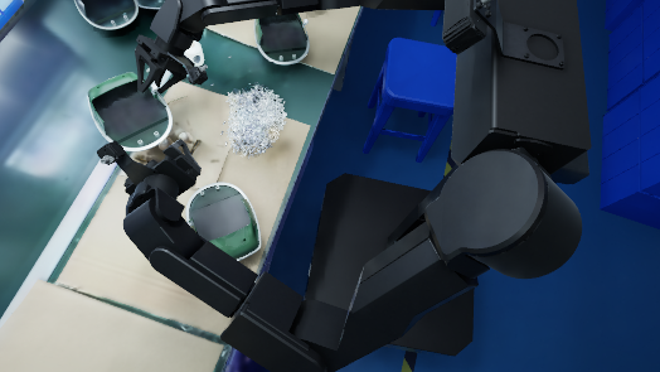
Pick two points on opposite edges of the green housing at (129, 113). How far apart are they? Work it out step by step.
Actual size: about 14.1 cm
Edges: (98, 129), (162, 97)
Size in pixels = sqrt((162 - 98)^2 + (129 - 97)^2) = 72 px
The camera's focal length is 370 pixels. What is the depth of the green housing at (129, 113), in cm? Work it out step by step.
Distance from the camera = focal length * actual size / size in pixels = 370 * 14.1 / 72 = 72.5 cm
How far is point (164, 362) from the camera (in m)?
0.732
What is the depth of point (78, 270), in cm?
77.4
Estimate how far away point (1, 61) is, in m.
0.952
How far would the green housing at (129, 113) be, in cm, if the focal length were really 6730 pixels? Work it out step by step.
Distance from the camera = focal length * actual size / size in pixels = 6730 * 14.1 / 72 = 1318.0 cm
